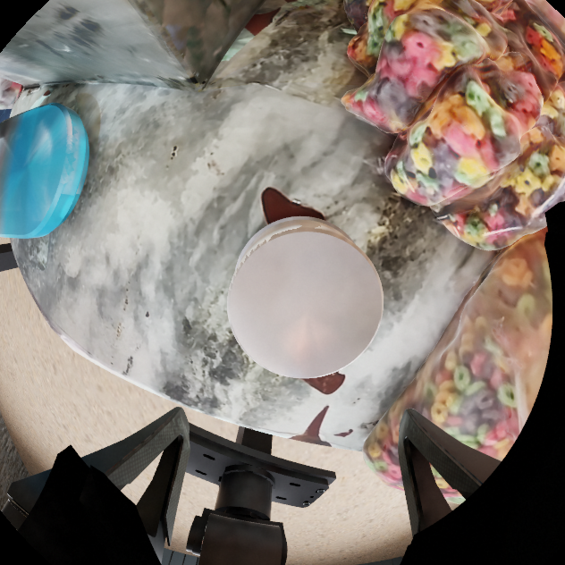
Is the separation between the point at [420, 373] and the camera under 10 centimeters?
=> no
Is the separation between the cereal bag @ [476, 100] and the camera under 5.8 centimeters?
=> no
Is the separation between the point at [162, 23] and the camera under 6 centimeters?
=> no
